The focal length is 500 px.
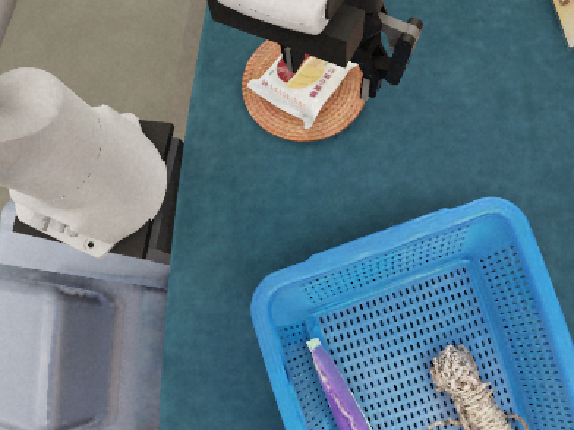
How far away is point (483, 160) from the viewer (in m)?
0.55

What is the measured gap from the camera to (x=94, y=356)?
0.67 m

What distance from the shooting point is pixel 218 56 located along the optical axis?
2.051ft

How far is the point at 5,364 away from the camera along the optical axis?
0.56 meters

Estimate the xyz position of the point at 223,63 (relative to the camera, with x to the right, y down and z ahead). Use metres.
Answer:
(-0.083, -0.194, 0.622)

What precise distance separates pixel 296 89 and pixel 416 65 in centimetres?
15.5

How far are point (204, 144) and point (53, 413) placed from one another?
39.6 centimetres

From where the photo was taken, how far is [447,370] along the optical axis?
0.47m

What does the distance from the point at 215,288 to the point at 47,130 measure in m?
0.27

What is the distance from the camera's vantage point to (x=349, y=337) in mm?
531

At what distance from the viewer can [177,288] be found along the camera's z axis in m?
0.57

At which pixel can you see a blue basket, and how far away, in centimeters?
(284, 302), 47.7 centimeters

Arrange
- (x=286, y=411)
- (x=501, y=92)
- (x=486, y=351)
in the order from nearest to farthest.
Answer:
(x=286, y=411) → (x=486, y=351) → (x=501, y=92)

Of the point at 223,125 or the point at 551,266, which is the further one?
the point at 223,125

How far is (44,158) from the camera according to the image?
1.259ft

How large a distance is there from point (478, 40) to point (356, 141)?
212mm

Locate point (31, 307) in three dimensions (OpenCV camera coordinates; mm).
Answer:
(-322, 121, 573)

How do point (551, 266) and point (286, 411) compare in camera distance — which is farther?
point (551, 266)
